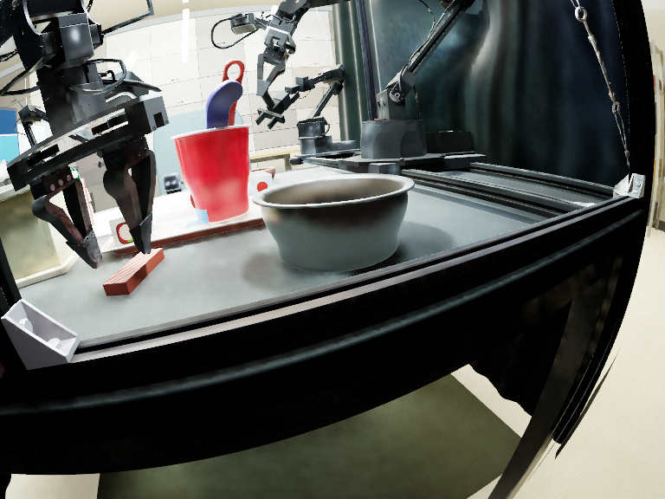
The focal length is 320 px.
Depth check: which is nearer the camera, the spot at pixel [46, 267] or the metal bowl at pixel [344, 238]? Answer in JSON. -> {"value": "metal bowl at pixel [344, 238]"}
Tell me how far into the scene the spot at pixel [338, 348] sits, measured from the camera. Use cm. Answer in JSON. -> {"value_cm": 14.0}
How much distance lies between the metal bowl at pixel [344, 238] and the spot at pixel [327, 147], point to point? Use cm. Answer in JSON. -> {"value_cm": 92.6}
how far between the spot at pixel [254, 362] and the spot at pixel [146, 347]
Use cm. Answer in JSON. -> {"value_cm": 4.8}
When you look at this picture and think about how far things are from the camera, which would you say is nearer, the spot at pixel [196, 428] or the spot at pixel [146, 347]? Answer in JSON. -> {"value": "spot at pixel [146, 347]"}
So how far away from us is the spot at pixel [17, 372] in this picture? Use cm. Answer in JSON. -> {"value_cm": 9.0}
